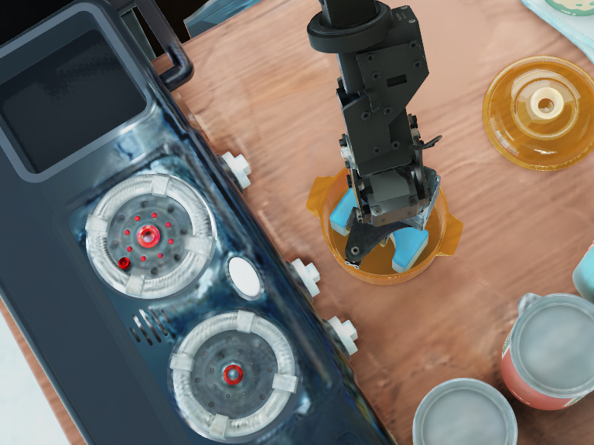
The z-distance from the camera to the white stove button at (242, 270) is 90.8 cm.
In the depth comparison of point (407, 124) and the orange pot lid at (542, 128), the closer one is point (407, 124).
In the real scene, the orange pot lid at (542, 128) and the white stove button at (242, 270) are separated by 23.7 cm, point to point.
